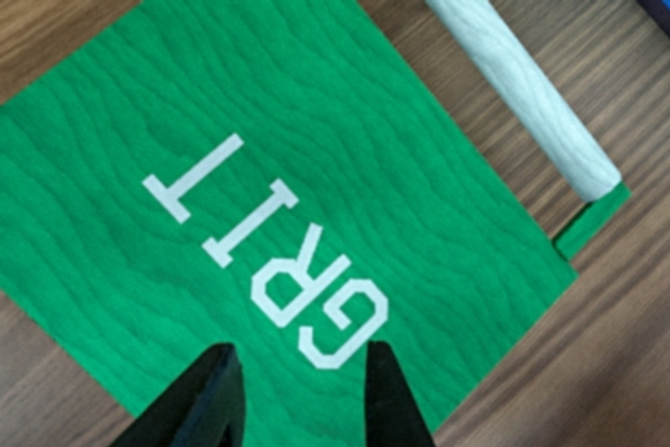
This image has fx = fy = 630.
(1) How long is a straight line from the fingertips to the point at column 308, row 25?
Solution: 12.8 centimeters.
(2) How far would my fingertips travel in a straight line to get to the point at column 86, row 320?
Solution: 9.6 centimeters.
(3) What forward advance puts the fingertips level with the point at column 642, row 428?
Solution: 12.4 centimeters.
